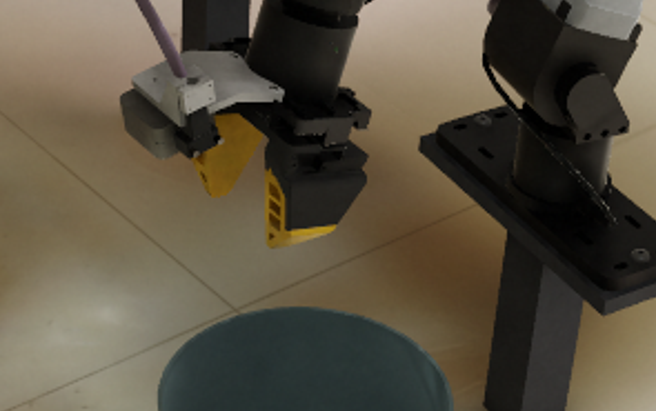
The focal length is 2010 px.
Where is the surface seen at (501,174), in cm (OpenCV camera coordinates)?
(11.6, -2.1, 134.6)

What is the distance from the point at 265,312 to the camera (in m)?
1.283

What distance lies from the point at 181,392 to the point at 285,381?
0.084 meters

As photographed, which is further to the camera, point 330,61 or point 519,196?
point 519,196

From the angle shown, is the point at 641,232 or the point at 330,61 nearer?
the point at 330,61

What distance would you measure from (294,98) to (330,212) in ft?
0.236

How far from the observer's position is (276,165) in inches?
45.30

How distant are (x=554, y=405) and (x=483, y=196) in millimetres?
182

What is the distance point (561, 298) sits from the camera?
4.496ft

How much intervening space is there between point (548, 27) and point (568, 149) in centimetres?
9.4

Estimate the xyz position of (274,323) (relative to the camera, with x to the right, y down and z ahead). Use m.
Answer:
(-0.034, 0.075, 1.290)

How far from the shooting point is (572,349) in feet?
4.622

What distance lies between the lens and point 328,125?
114.8cm

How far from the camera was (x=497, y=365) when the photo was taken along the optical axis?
1.426 meters

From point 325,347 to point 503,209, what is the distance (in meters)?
0.150

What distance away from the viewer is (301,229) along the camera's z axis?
117.5cm

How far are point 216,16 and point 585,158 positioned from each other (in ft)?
1.607

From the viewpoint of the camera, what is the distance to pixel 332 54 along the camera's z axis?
1154 mm

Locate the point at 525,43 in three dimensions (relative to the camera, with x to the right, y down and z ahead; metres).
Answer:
(0.123, -0.101, 1.245)

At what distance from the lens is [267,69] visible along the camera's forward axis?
1.158m
